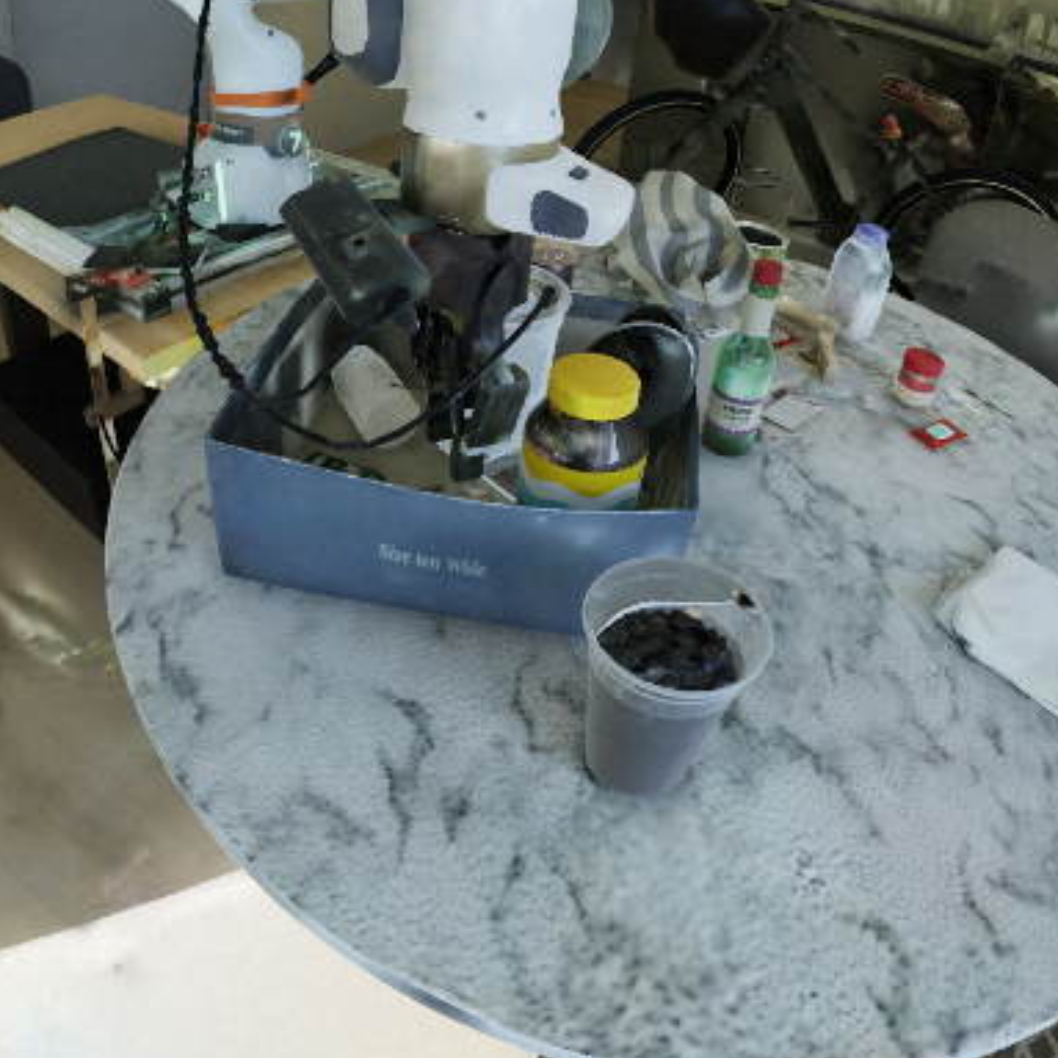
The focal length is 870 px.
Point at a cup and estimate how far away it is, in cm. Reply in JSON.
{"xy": [650, 769], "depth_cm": 44.0}
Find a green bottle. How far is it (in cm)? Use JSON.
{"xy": [722, 421], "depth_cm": 72.5}
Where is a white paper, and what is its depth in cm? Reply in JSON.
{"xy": [1056, 653], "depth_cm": 56.4}
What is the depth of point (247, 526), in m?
0.54
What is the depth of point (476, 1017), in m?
0.35
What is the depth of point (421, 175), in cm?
44.0
